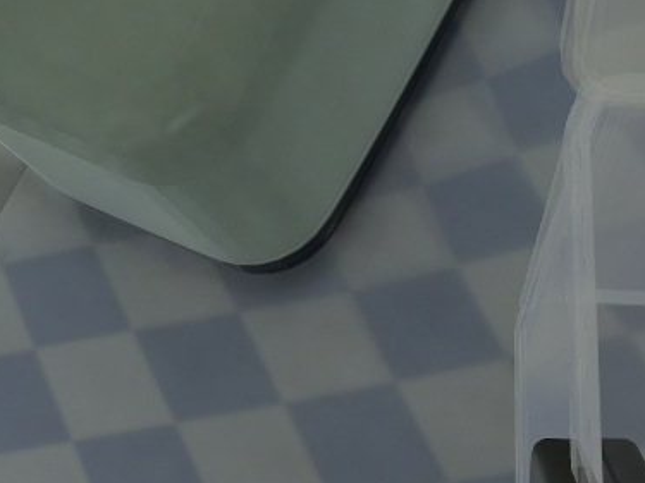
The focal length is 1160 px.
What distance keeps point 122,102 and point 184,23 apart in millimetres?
23

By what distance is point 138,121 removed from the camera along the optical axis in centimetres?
26.1

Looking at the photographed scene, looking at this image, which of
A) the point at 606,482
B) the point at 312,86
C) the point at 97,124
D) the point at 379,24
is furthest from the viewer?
the point at 379,24

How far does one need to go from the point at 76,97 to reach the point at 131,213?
73 millimetres

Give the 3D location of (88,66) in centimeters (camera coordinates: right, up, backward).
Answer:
(-5.3, 4.0, -26.6)

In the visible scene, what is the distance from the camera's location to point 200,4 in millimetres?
262

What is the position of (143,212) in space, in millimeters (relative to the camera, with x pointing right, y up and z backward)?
(-49, 8, -322)

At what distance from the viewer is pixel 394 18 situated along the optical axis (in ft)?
1.059

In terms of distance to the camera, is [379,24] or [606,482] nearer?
[606,482]

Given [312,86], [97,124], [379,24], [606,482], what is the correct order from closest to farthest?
1. [606,482]
2. [97,124]
3. [312,86]
4. [379,24]

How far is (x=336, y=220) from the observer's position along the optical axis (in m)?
0.345

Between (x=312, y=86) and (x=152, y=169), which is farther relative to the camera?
(x=312, y=86)

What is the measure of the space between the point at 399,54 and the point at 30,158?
0.109 m

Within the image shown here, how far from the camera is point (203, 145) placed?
0.872 feet

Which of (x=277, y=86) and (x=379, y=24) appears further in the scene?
(x=379, y=24)

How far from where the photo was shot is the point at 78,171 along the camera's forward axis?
0.309 m

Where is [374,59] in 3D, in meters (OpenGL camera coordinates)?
(0.014, 0.050, -0.321)

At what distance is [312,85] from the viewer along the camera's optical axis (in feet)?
0.962

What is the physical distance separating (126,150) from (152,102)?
0.015 m

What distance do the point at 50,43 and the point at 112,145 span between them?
28 mm

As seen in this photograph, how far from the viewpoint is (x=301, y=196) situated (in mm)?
315

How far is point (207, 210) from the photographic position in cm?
29.4

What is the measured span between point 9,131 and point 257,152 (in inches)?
2.72
